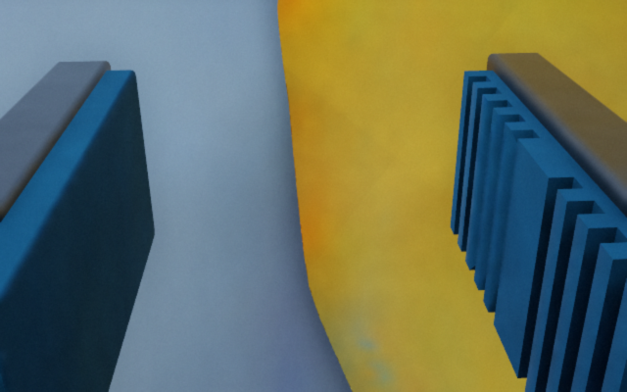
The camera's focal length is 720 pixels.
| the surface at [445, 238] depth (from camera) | 0.123 metres. |
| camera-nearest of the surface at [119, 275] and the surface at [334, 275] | The surface at [119, 275]. |
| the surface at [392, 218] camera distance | 0.121 metres. |
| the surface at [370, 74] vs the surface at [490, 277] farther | The surface at [370, 74]. |
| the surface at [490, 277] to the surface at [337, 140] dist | 0.053 metres. |
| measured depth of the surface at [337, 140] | 0.121 metres. |
